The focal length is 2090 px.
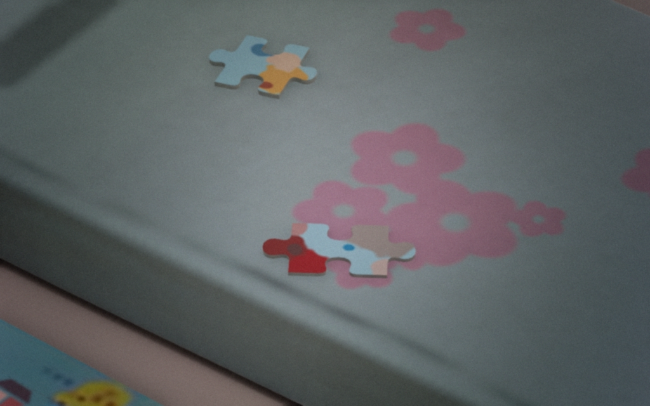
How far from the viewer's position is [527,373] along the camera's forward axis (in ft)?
1.754

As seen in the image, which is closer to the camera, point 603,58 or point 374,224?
point 374,224

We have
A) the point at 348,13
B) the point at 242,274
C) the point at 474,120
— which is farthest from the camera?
the point at 348,13

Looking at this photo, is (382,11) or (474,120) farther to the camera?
(382,11)

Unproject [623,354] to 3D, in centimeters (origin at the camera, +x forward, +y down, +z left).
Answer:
(54.0, 3.9, -7.7)

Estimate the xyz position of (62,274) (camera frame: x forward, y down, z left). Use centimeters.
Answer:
(60.7, 2.1, 7.6)

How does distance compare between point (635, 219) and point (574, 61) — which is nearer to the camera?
point (635, 219)

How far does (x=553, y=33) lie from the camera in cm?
65.4

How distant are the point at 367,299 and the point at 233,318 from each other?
0.039 metres

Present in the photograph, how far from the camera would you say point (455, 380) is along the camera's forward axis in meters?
0.533

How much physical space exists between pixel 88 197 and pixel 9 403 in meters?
0.063

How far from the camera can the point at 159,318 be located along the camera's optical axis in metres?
0.590

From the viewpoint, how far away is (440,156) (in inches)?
23.82

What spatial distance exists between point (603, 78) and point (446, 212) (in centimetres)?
8.2

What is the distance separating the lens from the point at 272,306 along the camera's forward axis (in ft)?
1.826

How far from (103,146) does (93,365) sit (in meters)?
0.066

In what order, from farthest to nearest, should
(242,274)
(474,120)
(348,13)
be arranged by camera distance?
(348,13) > (474,120) > (242,274)

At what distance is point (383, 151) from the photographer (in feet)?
1.992

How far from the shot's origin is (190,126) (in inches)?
24.30

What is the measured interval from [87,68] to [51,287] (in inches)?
2.78

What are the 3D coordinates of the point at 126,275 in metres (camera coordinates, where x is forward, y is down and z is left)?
(0.588, 0.020, 0.056)

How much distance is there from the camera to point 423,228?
1.901 feet

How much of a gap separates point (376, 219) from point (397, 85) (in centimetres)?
6.5
